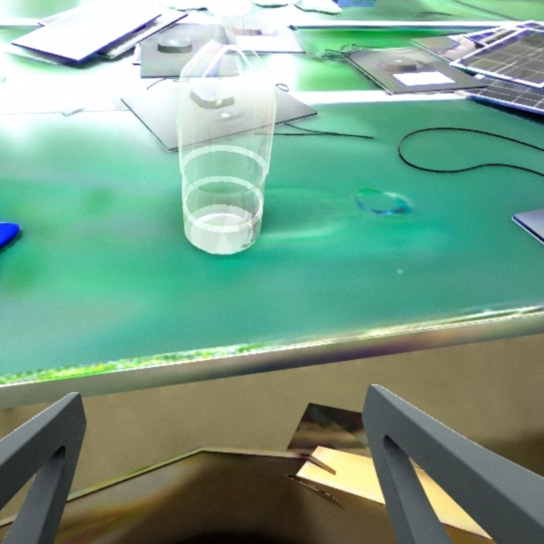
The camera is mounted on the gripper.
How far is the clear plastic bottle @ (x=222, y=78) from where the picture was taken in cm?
Roughly 21.2 cm from the viewpoint.
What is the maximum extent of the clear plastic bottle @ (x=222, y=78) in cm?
It's 16.1 cm long.
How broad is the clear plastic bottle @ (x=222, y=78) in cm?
Just about 6.6 cm.
